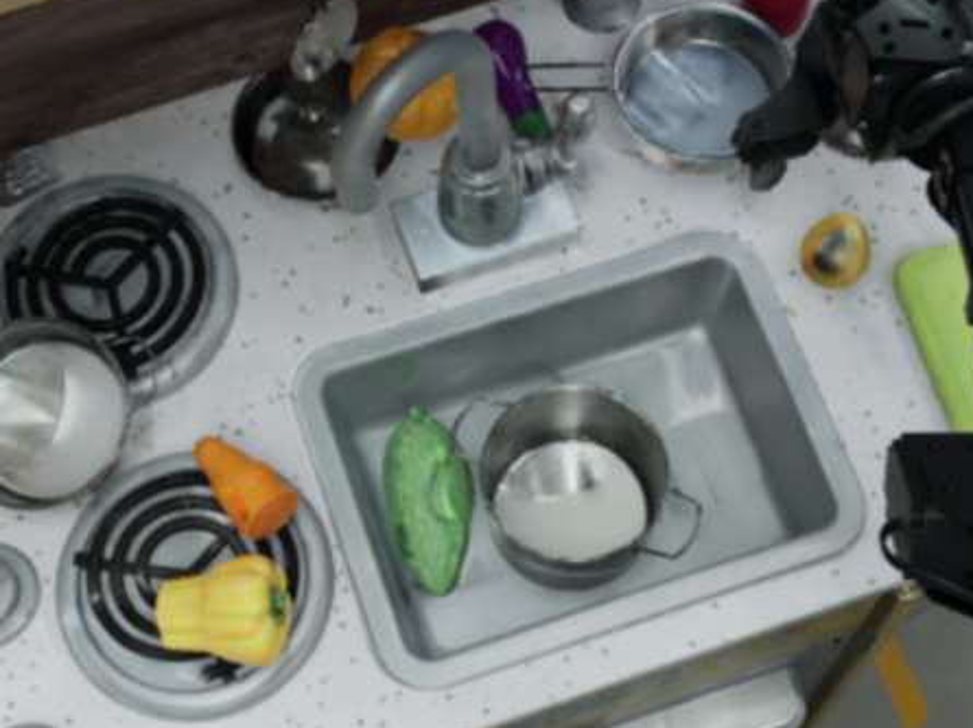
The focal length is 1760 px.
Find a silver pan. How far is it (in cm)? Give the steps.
Position in the image: (683, 99)
Edges: (622, 128), (693, 2)
Size in pixels = sqrt((693 - 622)^2 + (128 - 2)^2) = 145 px
Physical size: about 8.2 cm
Depth = focal length * physical size / size in pixels = 1760 * 8.2 / 145 = 99.5 cm
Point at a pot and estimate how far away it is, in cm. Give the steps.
Position in the image: (558, 486)
Edges: (534, 391), (621, 574)
Size in pixels = sqrt((621 - 534)^2 + (574 - 391)^2) = 203 px
Physical size: about 10.6 cm
Depth = focal length * physical size / size in pixels = 1760 * 10.6 / 203 = 91.9 cm
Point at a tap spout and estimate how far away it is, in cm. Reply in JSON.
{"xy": [368, 123], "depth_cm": 75.8}
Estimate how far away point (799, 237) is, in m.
0.947
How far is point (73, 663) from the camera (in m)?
0.869
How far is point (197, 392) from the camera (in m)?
0.924
